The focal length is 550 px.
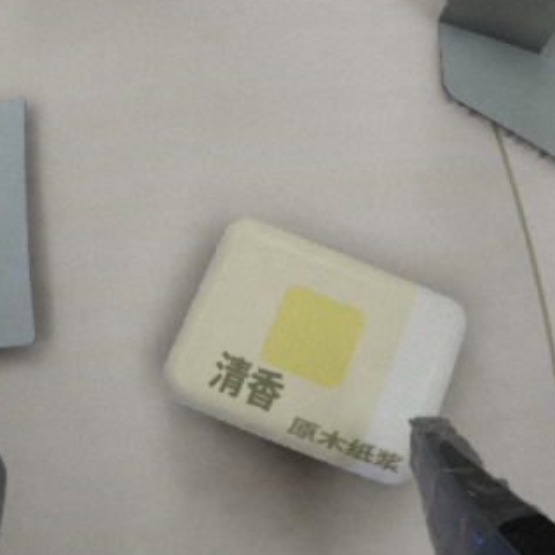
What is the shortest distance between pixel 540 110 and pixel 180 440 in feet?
0.565

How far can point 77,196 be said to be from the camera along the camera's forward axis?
0.169m

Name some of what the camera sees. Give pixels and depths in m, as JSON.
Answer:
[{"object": "grey metal bookend", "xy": [541, 61], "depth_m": 0.193}]

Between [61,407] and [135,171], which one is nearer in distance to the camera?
[61,407]

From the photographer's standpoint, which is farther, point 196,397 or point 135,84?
point 135,84

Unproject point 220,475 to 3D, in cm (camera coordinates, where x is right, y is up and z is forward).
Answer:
(-1.6, -5.7, 15.0)

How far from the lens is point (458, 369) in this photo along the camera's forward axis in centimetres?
16.2

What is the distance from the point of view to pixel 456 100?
0.184m

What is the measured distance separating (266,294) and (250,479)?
0.056 meters

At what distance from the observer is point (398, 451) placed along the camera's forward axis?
0.127m

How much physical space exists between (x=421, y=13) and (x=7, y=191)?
0.170 m

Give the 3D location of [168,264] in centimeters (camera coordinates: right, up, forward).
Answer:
(-3.3, 0.4, 16.5)

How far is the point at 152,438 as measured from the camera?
151mm

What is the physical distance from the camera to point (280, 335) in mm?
133

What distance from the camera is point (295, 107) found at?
0.182 metres

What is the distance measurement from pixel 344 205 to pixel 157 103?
0.239 feet

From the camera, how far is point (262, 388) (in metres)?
0.129
